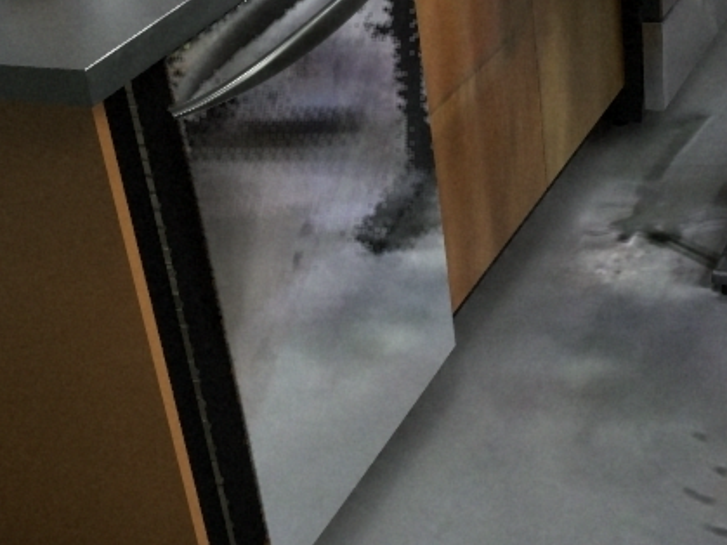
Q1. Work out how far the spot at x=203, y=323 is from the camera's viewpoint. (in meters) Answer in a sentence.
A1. From the viewpoint of this photo, the spot at x=203, y=323 is 1.62 m away.

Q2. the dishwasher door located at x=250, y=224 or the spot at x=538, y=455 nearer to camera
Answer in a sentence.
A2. When the dishwasher door located at x=250, y=224 and the spot at x=538, y=455 are compared by distance to the camera, the closer is the dishwasher door located at x=250, y=224.

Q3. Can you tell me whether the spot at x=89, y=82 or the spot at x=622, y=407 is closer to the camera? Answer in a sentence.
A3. Of the spot at x=622, y=407 and the spot at x=89, y=82, the one nearer the lens is the spot at x=89, y=82.

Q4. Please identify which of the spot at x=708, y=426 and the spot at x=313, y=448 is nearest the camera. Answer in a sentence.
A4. Comparing the spot at x=708, y=426 with the spot at x=313, y=448, the nearer to the camera is the spot at x=313, y=448.

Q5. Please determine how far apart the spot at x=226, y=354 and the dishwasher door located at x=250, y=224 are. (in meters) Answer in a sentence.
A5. The distance of the spot at x=226, y=354 from the dishwasher door located at x=250, y=224 is about 0.15 m.

